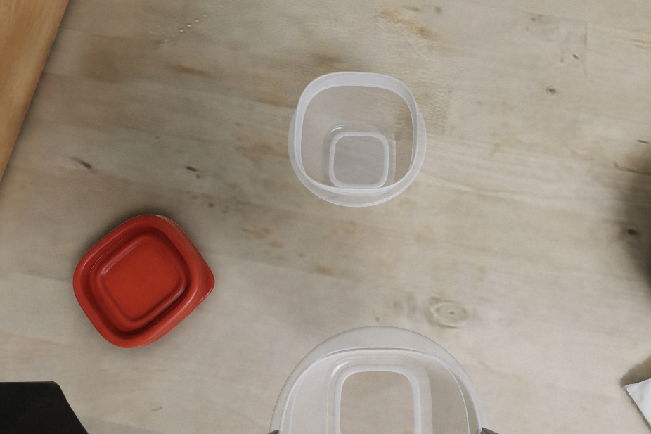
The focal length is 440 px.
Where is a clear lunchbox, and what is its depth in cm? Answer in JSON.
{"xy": [361, 148], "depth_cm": 28.3}
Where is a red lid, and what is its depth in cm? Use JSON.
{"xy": [121, 287], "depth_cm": 25.8}
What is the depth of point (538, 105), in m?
0.293
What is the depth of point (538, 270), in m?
0.266
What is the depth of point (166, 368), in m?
0.252
